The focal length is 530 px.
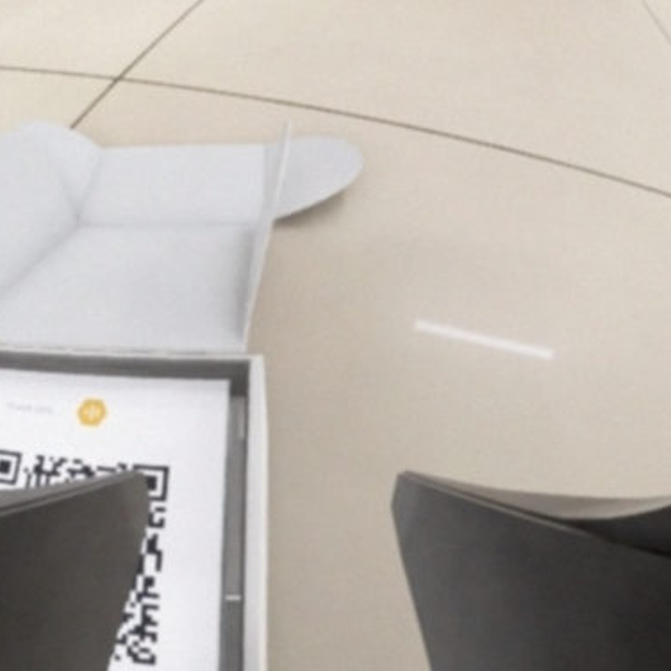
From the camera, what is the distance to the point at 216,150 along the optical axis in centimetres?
34.8

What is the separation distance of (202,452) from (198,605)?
0.05 meters

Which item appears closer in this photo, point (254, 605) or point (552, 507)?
point (552, 507)

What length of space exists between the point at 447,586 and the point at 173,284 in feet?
0.60

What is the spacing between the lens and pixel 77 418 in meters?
0.17

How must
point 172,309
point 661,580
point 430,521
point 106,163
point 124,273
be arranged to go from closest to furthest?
point 661,580, point 430,521, point 172,309, point 124,273, point 106,163

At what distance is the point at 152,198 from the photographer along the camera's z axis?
31.9 centimetres

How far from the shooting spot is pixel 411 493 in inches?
3.90

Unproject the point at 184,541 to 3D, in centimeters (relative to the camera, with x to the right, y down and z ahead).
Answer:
(-4.5, 6.6, 15.5)

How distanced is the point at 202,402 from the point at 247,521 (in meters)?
0.05

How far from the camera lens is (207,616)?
14.3 cm

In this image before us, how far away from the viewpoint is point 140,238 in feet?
0.93

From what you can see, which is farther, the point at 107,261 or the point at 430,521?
the point at 107,261

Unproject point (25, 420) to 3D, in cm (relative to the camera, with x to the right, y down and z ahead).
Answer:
(-10.9, 3.4, 16.8)

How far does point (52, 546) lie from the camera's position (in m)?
0.06

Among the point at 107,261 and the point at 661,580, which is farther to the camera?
the point at 107,261

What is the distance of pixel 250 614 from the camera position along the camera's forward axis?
13.6 centimetres

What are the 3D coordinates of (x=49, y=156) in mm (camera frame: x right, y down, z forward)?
(-186, -112, 296)

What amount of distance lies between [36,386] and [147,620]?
94 mm

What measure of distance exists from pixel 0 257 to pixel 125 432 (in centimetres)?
11.1

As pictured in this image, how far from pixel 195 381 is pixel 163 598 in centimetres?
7.7

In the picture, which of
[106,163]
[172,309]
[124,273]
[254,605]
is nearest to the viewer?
[254,605]

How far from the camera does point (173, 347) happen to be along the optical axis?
17.9 centimetres
